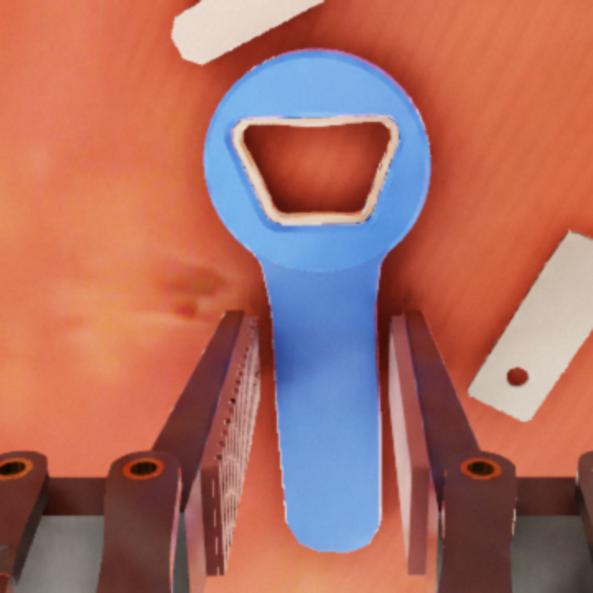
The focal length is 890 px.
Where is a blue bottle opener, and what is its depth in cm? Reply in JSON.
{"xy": [331, 414], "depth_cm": 21.3}
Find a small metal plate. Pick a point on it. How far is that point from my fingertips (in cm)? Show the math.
Where the fingertips would meet: at (324, 359), depth ~ 21.0 cm
Small metal plate: at (574, 264), depth ~ 20.4 cm
Forward = object depth - fingertip depth = 20.4 - 21.0 = -0.6 cm
Right of the fingertips ~ 5.7 cm
Down from the fingertips ~ -2.2 cm
Distance = sqrt(forward**2 + right**2 + down**2) = sqrt((-0.6)**2 + 5.7**2 + (-2.2)**2) = 6.1 cm
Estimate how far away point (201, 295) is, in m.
0.22
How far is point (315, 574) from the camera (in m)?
0.24
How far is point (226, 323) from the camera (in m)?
0.20
